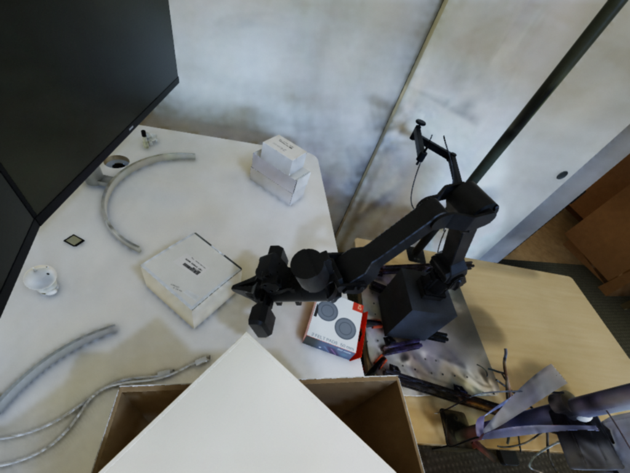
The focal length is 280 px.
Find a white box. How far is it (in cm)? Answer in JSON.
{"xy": [192, 273], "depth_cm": 58.0}
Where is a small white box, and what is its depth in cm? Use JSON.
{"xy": [276, 190], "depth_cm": 90.5}
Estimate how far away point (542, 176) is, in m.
1.628
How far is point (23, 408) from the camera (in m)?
0.442
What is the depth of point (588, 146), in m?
1.503
